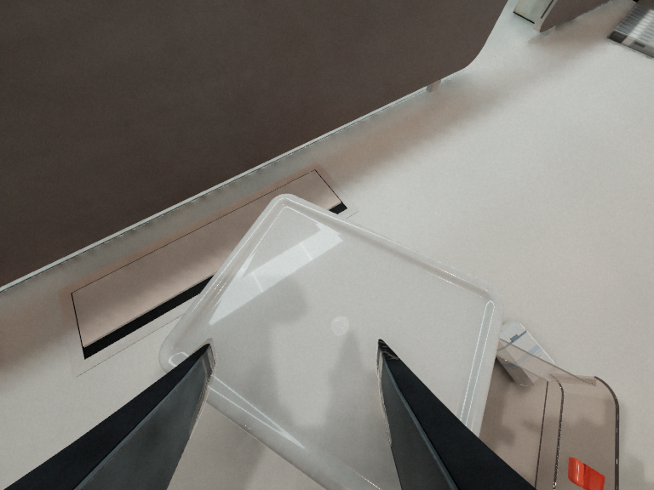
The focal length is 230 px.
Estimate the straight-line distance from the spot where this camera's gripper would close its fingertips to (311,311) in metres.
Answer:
0.04

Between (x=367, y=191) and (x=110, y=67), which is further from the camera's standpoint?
(x=367, y=191)

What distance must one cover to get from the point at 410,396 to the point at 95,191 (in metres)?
0.35

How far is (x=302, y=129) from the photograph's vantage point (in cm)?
34.9

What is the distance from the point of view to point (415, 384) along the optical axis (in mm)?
73

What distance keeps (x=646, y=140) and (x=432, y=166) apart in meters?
0.40

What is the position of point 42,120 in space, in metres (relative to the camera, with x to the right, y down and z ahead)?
(-0.235, -0.103, 0.188)

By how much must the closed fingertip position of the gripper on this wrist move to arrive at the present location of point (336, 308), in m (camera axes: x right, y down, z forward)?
(0.020, -0.009, 0.037)

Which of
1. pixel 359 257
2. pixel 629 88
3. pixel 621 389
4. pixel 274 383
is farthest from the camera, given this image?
pixel 629 88

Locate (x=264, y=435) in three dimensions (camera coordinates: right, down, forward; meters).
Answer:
(-0.030, 0.091, 0.109)

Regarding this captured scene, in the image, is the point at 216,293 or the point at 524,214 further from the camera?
the point at 524,214

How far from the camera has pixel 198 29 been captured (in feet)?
0.65

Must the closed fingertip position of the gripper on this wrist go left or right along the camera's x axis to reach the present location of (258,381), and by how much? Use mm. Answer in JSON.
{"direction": "left", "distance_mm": 22}

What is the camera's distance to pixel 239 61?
234 millimetres

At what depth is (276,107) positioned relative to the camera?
297 millimetres

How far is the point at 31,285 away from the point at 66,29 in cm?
31.7

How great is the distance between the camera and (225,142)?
0.29 m

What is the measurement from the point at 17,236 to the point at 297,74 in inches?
14.06

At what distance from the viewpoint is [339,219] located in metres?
0.16

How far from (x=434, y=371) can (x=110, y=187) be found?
35.8 cm

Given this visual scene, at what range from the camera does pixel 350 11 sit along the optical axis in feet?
0.84

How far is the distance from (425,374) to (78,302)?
400 mm

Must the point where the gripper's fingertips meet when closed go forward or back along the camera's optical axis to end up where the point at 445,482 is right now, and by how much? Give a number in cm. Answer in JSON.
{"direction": "back", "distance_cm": 5.1}

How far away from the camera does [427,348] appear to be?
12.7 centimetres

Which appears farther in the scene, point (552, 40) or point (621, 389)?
point (552, 40)

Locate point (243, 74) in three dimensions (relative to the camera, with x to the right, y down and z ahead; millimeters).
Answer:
(-90, -184, 245)

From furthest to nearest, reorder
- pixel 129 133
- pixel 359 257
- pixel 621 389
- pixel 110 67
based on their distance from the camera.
pixel 621 389
pixel 129 133
pixel 110 67
pixel 359 257
